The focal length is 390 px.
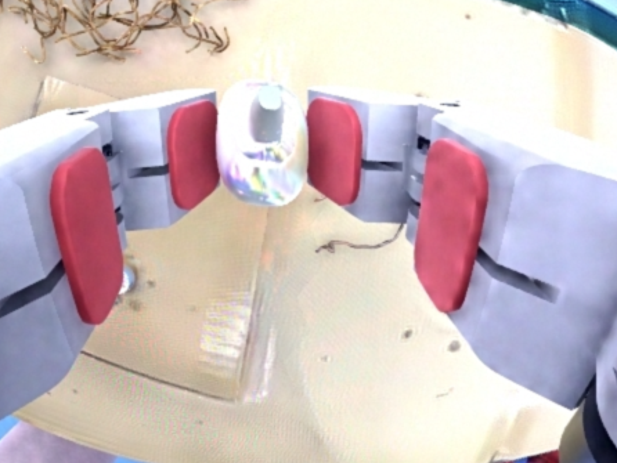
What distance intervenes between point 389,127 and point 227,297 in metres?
0.158

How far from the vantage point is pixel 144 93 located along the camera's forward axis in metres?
0.207

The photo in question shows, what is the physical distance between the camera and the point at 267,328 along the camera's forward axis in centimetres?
23.2

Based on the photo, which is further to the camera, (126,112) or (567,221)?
(126,112)

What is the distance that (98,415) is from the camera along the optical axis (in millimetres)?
225

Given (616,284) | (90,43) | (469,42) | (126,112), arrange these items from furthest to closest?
(469,42) → (90,43) → (126,112) → (616,284)

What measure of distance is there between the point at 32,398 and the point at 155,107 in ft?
0.244

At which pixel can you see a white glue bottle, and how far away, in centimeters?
(269, 109), 6.1 centimeters

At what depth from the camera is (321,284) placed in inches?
9.20

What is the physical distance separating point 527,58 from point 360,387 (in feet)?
0.854

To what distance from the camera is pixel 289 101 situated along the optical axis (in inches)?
4.34

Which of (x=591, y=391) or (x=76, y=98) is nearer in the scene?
(x=591, y=391)

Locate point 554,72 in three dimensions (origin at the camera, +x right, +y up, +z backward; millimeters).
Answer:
(195, 113, -244)

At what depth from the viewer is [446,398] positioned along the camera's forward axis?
0.839ft

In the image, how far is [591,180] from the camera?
0.136 ft

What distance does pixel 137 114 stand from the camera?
8.9 centimetres

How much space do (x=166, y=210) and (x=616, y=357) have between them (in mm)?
104

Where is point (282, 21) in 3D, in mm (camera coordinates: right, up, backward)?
(-14, 128, -214)
